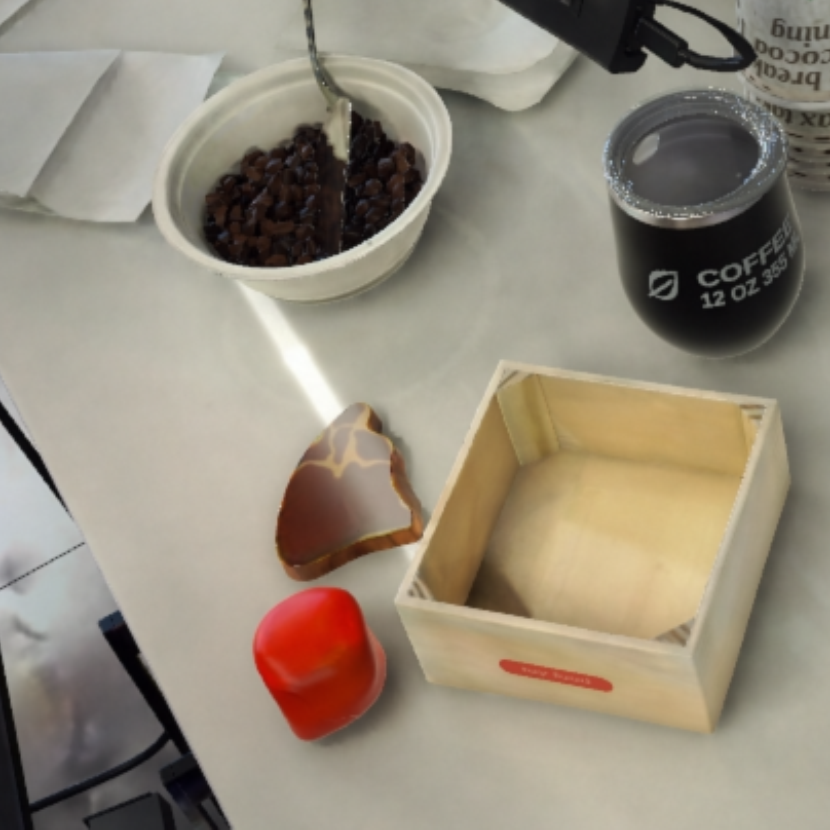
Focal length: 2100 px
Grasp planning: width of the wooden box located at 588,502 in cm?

14.5 cm

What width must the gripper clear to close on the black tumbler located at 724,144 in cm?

8.5 cm

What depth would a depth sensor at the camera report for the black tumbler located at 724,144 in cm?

95.9 cm

